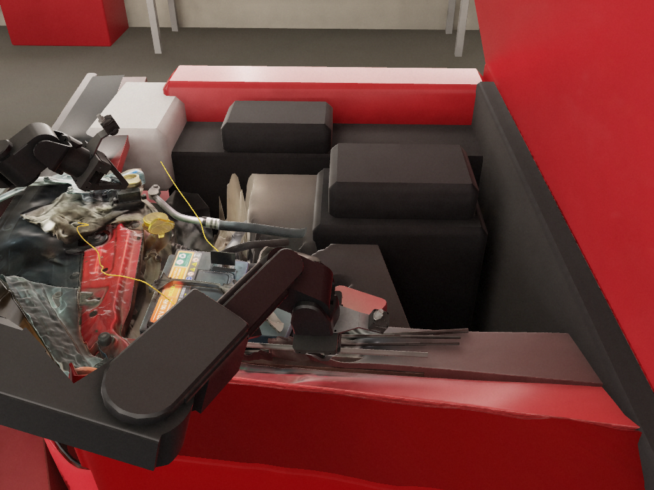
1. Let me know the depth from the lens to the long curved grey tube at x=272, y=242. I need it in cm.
143 cm
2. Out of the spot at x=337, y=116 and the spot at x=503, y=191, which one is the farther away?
The spot at x=337, y=116
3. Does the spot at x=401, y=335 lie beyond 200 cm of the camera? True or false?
False
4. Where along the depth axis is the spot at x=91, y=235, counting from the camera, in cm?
133 cm
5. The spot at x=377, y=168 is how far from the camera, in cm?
155 cm
